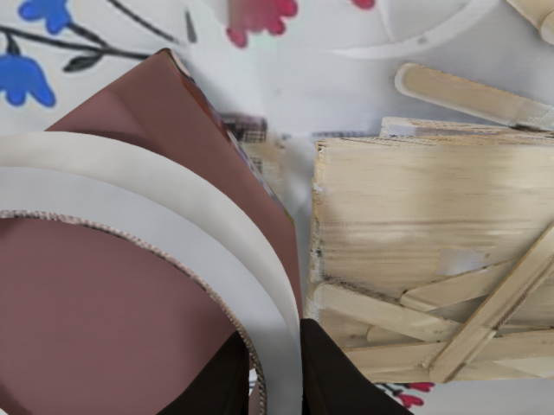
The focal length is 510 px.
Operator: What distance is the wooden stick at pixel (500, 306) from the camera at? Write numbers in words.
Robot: One hundred sixty-eight millimetres
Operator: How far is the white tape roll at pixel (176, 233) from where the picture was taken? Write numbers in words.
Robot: Eighty-three millimetres
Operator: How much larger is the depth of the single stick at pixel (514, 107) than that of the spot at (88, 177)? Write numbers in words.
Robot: Ninety-three millimetres
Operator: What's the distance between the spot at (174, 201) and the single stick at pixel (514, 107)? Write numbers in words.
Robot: One hundred thirty-six millimetres
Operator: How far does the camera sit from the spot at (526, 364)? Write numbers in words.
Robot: One hundred eighty-two millimetres
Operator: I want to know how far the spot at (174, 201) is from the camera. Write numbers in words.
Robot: Eighty-four millimetres
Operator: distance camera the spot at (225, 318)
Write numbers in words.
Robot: One hundred twenty-five millimetres
